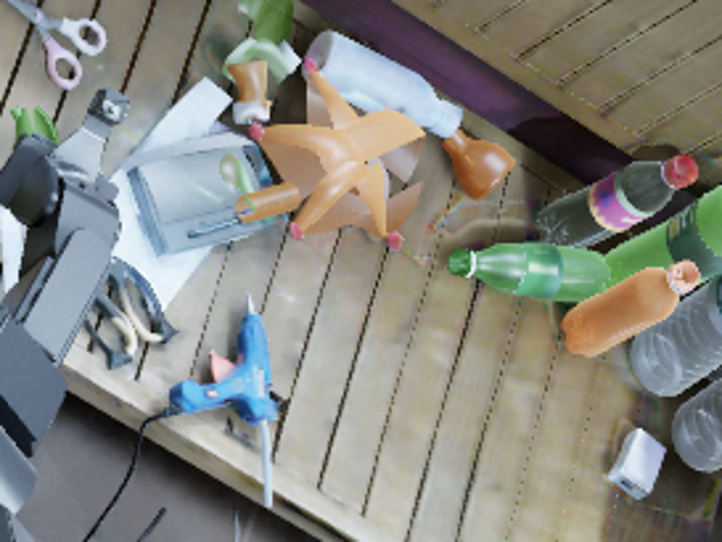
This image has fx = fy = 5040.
the blue hot glue gun at (x=249, y=374) camera depth: 14.9 ft
depth of the point at (x=67, y=19): 15.1 ft
measured distance the point at (x=273, y=493) to the blue hot glue gun at (x=249, y=374): 0.4 ft
lens-to-point at (x=482, y=382) distance: 15.6 ft
